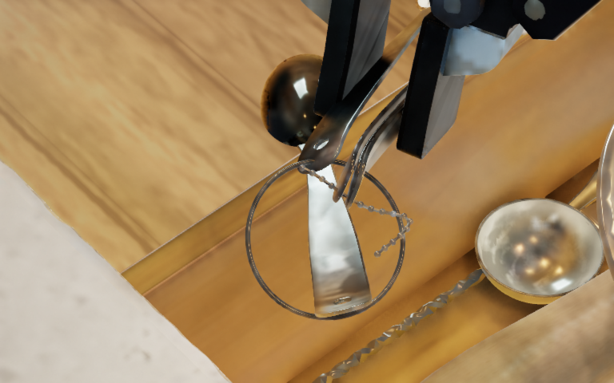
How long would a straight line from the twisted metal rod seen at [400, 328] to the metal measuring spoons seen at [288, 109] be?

roughly 194mm

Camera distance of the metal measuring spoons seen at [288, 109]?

roughly 544mm

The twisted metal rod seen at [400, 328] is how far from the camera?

roughly 723mm

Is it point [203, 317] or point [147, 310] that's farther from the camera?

point [203, 317]

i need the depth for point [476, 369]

roughly 668mm

